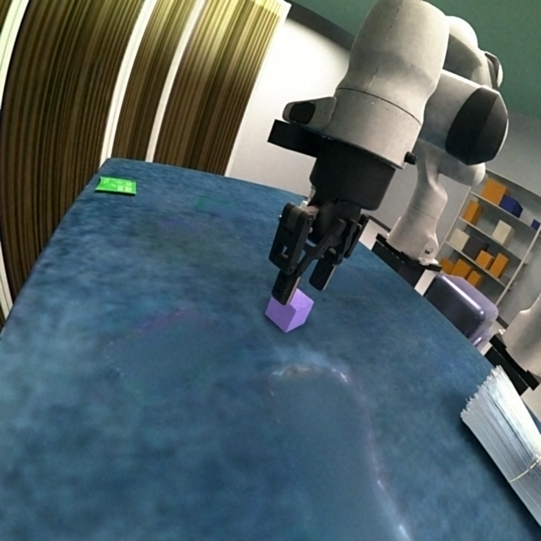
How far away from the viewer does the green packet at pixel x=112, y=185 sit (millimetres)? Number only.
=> 506
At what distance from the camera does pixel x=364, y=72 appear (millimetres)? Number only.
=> 180
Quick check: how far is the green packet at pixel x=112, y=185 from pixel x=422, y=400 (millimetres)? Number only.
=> 663
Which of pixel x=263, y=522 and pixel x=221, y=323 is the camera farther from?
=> pixel x=221, y=323
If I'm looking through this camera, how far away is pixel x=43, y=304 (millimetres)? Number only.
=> 208
